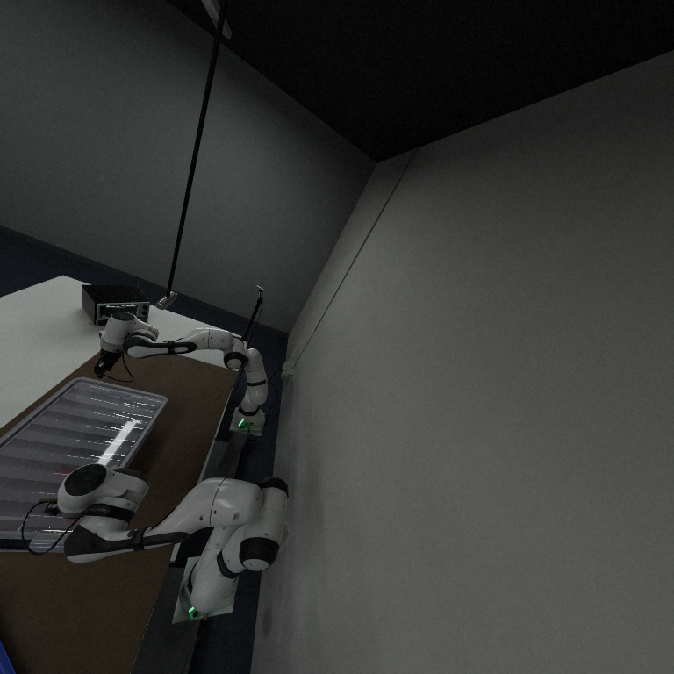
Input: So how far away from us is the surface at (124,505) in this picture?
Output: The camera is 578 mm from the surface at (124,505).
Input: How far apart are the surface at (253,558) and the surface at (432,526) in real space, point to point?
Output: Around 489 mm, point to point.
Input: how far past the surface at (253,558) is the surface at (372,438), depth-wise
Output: 443 mm behind.
